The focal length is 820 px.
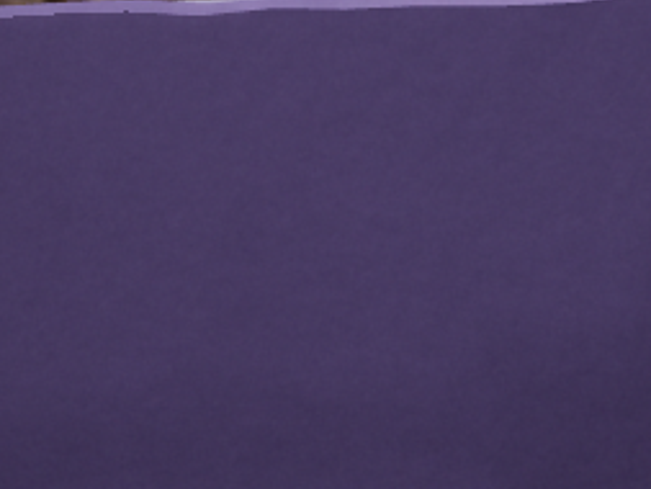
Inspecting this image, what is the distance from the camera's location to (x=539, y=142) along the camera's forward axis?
0.070 meters

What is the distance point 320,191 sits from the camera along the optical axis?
0.236 ft

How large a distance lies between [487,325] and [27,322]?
0.042 metres

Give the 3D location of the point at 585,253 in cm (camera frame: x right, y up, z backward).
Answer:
(2.3, -0.1, -7.2)

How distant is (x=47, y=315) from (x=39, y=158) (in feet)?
0.048

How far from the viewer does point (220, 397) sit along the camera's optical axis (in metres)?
0.077

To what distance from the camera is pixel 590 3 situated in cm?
6.7

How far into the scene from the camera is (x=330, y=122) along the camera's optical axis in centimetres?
7.0

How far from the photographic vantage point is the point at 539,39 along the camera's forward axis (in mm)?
68

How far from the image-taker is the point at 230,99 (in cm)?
7.0

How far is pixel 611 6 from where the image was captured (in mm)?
67

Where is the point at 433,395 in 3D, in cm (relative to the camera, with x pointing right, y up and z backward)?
(1.0, -1.3, -7.6)

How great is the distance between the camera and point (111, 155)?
7.2cm

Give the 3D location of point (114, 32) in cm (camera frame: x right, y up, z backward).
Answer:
(-1.8, 1.8, -7.0)
